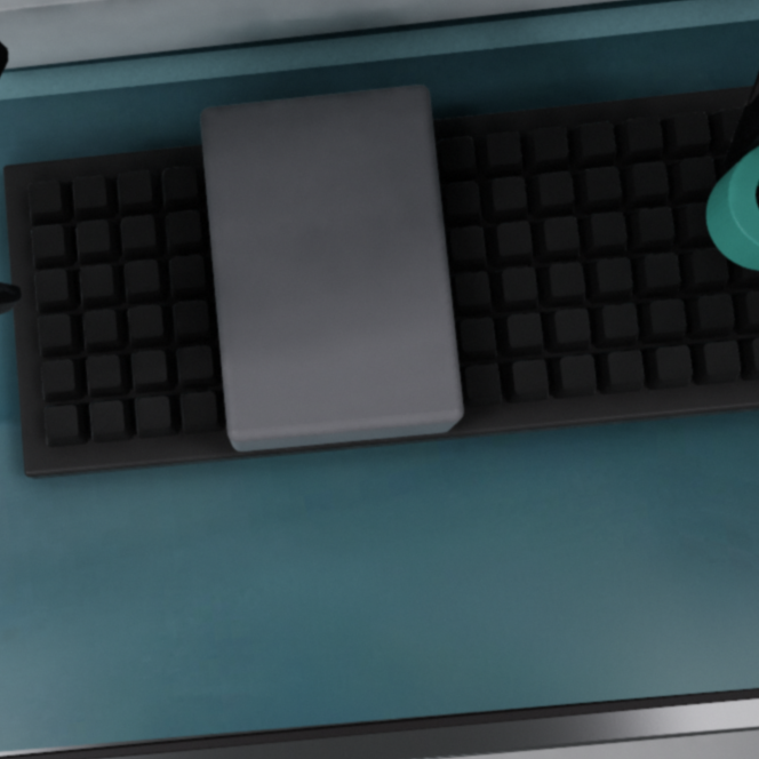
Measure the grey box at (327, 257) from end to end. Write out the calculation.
Actual span ~ 13.2 cm
Opposite edges: (311, 96), (347, 441)
Apparent span = sqrt((347 - 311)**2 + (441 - 96)**2) = 347 px
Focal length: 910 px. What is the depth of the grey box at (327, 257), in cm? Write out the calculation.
Depth = focal length * actual span / apparent span = 910 * 13.2 / 347 = 34.6 cm
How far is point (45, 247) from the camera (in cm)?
37.7
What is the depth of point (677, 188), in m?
0.370
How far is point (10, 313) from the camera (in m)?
0.397
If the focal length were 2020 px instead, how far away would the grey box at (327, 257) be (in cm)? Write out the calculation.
Depth = focal length * actual span / apparent span = 2020 * 13.2 / 347 = 76.8 cm
